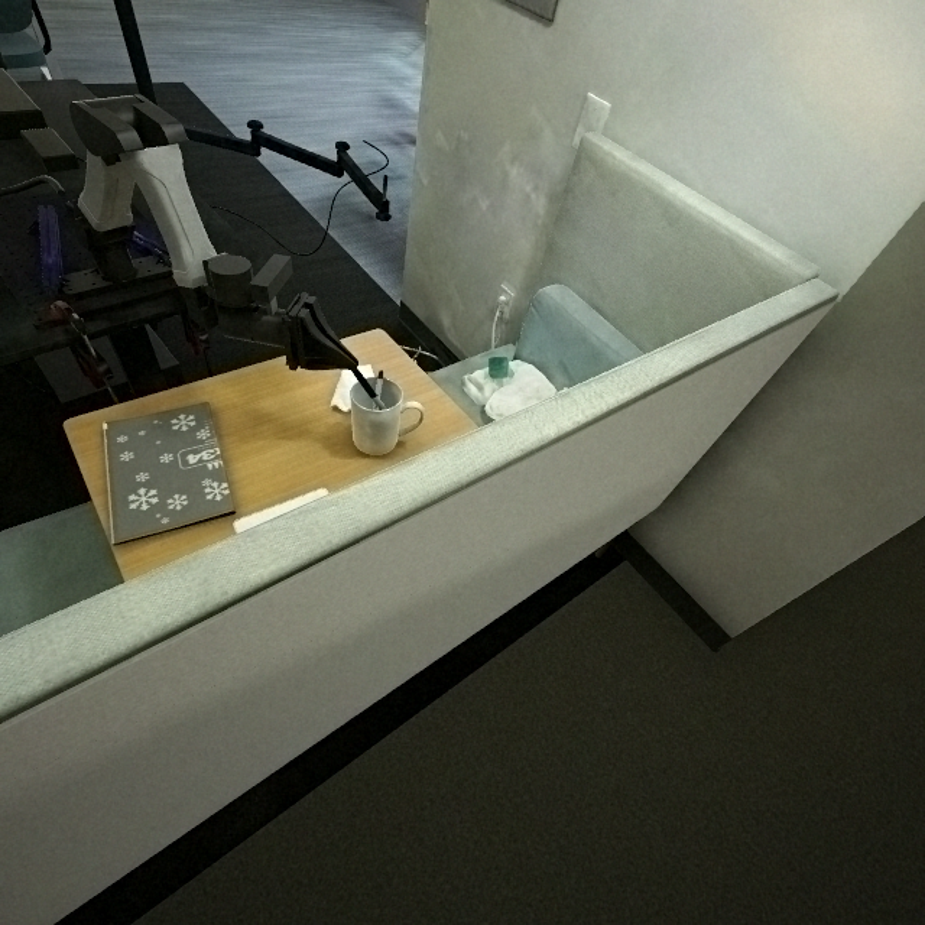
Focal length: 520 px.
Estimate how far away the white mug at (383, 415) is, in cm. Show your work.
Actual size ~ 12.8 cm
Edge pixels: (351, 418), (424, 412)
Size in pixels = sqrt((424 - 351)**2 + (418 - 412)**2) = 73 px
Depth = focal length * actual size / size in pixels = 520 * 12.8 / 73 = 91.2 cm
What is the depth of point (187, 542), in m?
0.79
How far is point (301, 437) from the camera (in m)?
0.96
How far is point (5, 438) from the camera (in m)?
1.70
